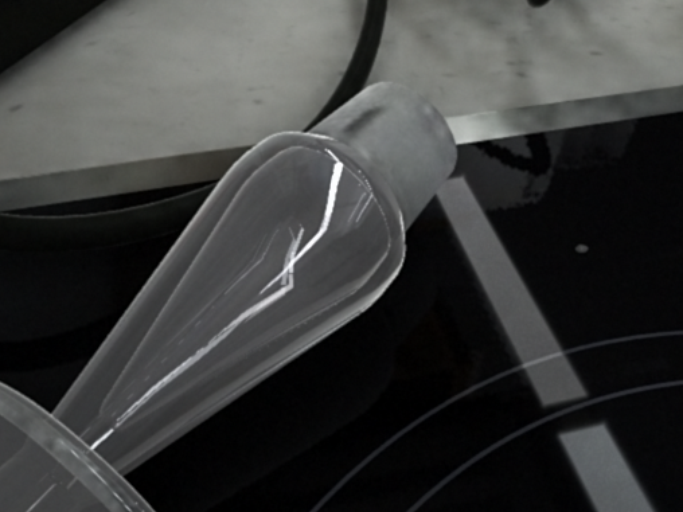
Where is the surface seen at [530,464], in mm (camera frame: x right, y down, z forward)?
(25, 28, 92)

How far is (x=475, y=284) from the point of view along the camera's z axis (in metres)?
0.11

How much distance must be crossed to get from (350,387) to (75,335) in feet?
0.14

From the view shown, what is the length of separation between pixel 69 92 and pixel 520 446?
13.2 cm

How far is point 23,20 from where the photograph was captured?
0.540 feet

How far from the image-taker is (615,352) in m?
0.10

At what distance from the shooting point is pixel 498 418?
0.10 metres

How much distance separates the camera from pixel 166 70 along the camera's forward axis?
0.551 ft

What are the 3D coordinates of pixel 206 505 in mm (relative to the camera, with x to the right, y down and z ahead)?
(-17, 31, 89)

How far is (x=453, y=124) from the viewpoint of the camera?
5.69 inches

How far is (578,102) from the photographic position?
15.0 cm

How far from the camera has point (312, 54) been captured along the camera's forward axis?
17.3cm

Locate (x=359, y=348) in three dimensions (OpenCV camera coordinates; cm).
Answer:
(0.3, 1.4, 10.5)

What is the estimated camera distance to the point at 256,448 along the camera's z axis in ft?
0.31

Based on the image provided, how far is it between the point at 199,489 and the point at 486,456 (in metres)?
0.04
